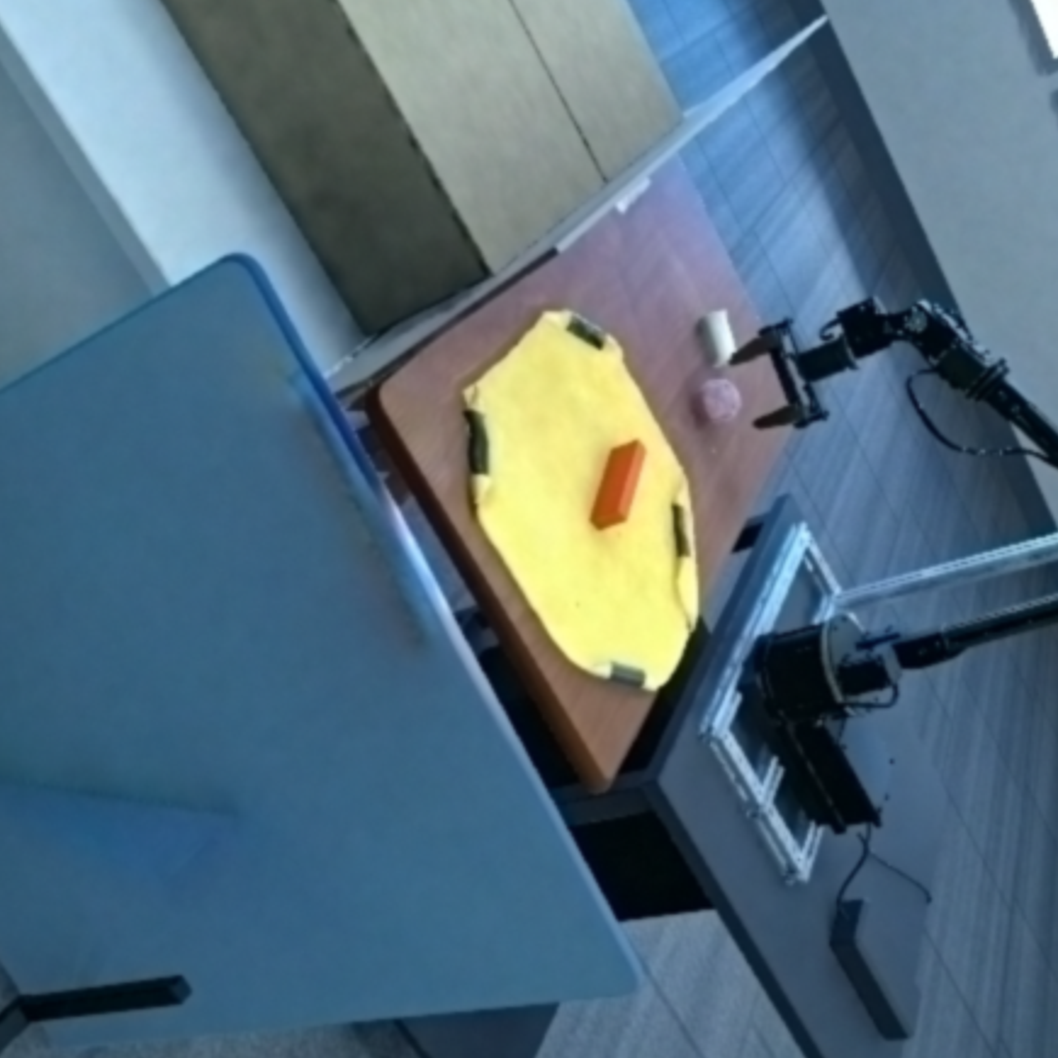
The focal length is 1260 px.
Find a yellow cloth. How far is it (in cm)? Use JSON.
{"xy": [553, 456], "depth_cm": 97.2}
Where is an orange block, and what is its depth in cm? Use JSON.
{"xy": [616, 470], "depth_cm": 101.5}
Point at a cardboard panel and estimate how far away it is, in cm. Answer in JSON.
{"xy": [404, 341], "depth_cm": 89.8}
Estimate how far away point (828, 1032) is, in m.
1.197
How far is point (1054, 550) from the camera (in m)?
1.317
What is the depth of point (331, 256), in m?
0.979
